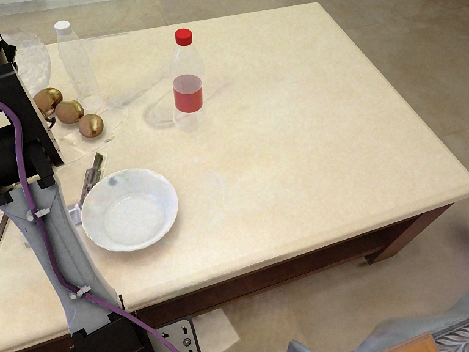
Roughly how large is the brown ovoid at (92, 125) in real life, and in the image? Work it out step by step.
Real size ≈ 5.3 cm
Edges: (78, 125), (103, 125)
Apparent size = 103 - 78 = 25 px
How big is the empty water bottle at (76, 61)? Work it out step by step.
Real size ≈ 20.6 cm
Edges: (59, 21), (96, 108)
Apparent size = √((96 - 59)² + (108 - 21)²) = 95 px
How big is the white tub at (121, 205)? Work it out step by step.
Real size ≈ 17.5 cm
Edges: (81, 209), (178, 209)
Apparent size = 178 - 81 = 97 px
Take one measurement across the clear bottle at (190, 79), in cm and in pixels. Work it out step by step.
Real size ≈ 7.0 cm
Edges: (170, 82), (204, 78)
Apparent size = √((204 - 170)² + (82 - 78)²) = 34 px
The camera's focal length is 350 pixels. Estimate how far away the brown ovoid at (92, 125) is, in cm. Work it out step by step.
Distance = focal length · real size / apparent size = 350 · 5.3 / 25 = 74.2 cm
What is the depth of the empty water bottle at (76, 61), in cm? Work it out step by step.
Distance = focal length · real size / apparent size = 350 · 20.6 / 95 = 75.9 cm
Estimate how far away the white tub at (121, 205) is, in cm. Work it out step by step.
Distance = focal length · real size / apparent size = 350 · 17.5 / 97 = 63.1 cm
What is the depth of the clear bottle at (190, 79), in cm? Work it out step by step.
Distance = focal length · real size / apparent size = 350 · 7.0 / 34 = 72.1 cm
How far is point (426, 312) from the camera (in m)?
1.056
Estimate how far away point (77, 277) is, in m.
0.410
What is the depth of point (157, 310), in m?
0.884
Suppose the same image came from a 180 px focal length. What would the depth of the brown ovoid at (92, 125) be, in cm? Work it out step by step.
Distance = focal length · real size / apparent size = 180 · 5.3 / 25 = 38.2 cm
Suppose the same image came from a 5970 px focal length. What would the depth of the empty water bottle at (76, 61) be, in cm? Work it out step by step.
Distance = focal length · real size / apparent size = 5970 · 20.6 / 95 = 1294.5 cm
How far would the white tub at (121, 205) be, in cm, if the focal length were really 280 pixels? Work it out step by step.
Distance = focal length · real size / apparent size = 280 · 17.5 / 97 = 50.5 cm
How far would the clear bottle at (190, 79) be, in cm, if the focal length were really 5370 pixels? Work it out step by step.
Distance = focal length · real size / apparent size = 5370 · 7.0 / 34 = 1105.6 cm
